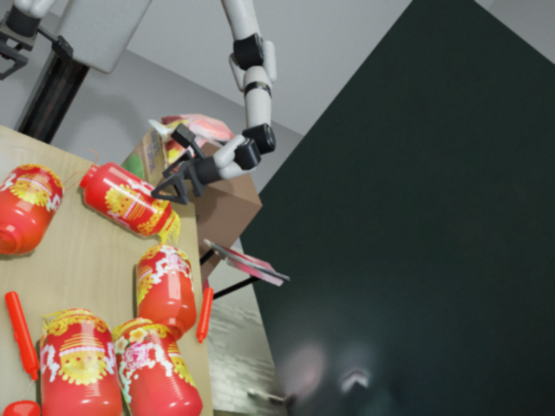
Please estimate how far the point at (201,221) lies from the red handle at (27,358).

About 0.74m

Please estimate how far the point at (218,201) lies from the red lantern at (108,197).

About 0.40m

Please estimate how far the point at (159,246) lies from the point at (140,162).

About 0.55m

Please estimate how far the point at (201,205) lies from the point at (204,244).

About 0.15m

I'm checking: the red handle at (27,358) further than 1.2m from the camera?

No

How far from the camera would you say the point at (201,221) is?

About 1.54m

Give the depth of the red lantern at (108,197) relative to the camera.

About 1.16m

